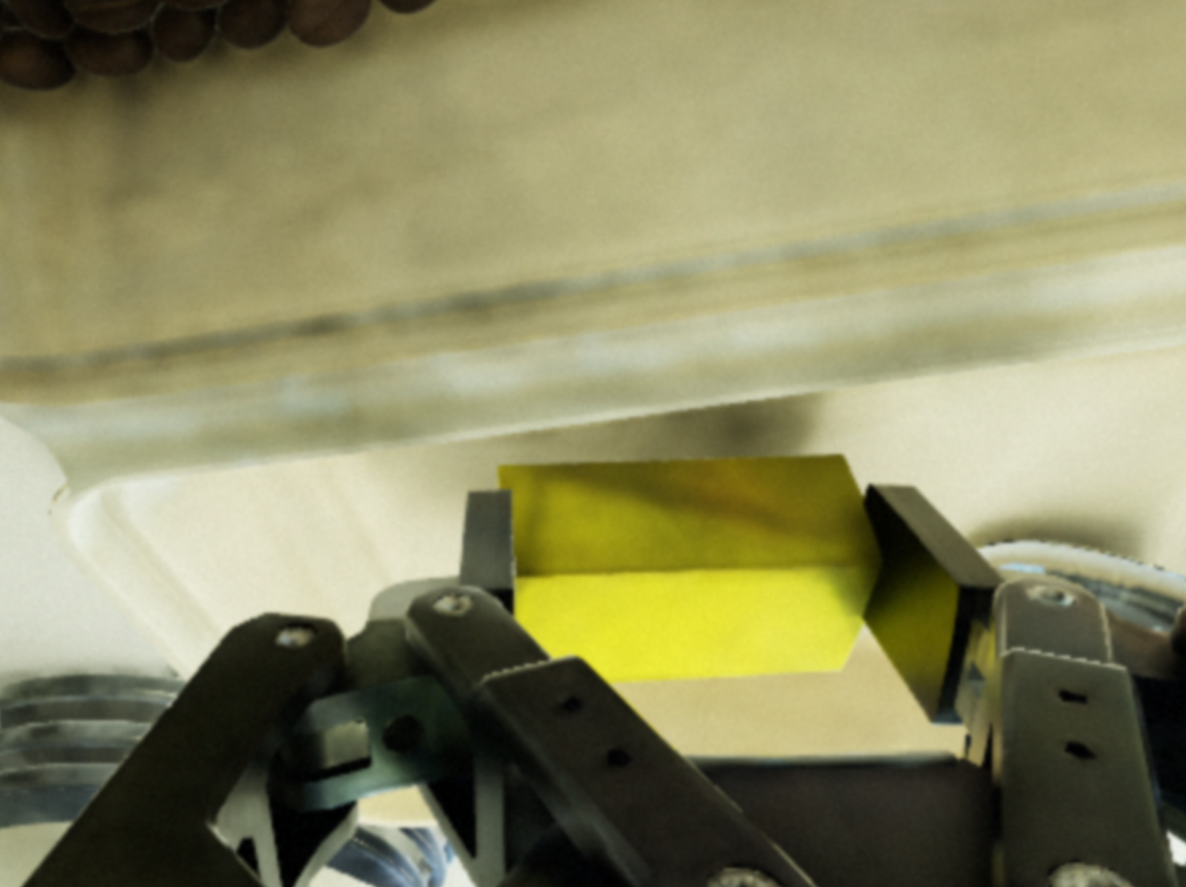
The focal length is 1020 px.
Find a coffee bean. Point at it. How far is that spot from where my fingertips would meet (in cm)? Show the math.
Where the fingertips would meet: at (681, 535), depth ~ 17.2 cm
Coffee bean: at (130, 60), depth ~ 13.1 cm
Forward = object depth - fingertip depth = 13.1 - 17.2 = -4.1 cm
Right of the fingertips ~ -7.8 cm
Down from the fingertips ~ -6.0 cm
Straight-line distance = sqrt(forward**2 + right**2 + down**2) = sqrt((-4.1)**2 + (-7.8)**2 + (-6.0)**2) = 10.7 cm
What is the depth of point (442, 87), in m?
0.13
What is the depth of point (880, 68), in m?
0.12
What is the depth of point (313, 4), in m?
0.12
